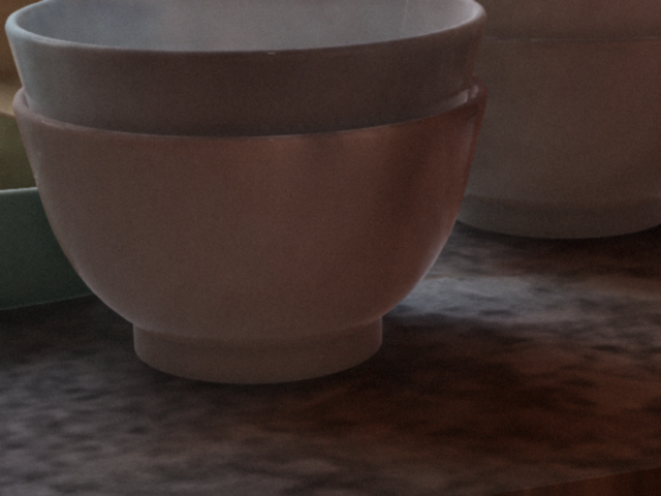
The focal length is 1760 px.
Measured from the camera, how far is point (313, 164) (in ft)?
1.14

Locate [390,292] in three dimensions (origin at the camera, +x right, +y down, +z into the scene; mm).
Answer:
(13, 10, 378)

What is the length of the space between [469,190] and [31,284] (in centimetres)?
12.9

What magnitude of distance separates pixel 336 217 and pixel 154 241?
0.122 ft

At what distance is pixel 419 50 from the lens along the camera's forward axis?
0.35 metres

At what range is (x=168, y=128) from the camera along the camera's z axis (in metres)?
0.35

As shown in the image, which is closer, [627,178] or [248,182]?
[248,182]

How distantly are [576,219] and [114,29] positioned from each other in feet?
0.47

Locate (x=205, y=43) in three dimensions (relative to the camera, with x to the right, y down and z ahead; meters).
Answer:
(-0.031, -0.051, 0.436)

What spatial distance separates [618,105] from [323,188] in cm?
13.1

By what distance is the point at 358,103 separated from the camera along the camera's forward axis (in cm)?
35.0

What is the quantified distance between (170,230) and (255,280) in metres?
0.02

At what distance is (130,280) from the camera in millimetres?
368

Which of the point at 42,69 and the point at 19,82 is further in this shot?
the point at 19,82

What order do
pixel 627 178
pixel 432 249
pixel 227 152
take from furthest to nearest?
1. pixel 627 178
2. pixel 432 249
3. pixel 227 152

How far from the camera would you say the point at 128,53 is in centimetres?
34.3

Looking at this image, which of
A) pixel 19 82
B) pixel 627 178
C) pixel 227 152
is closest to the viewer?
pixel 227 152

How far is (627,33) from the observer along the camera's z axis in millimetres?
448

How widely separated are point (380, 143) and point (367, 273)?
1.20 inches

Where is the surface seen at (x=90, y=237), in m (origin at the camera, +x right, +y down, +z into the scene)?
(-0.050, -0.002, 0.368)

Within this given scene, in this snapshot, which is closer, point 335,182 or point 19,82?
point 335,182

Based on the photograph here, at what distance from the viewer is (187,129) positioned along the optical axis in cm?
34.7

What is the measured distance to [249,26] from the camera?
0.44 metres
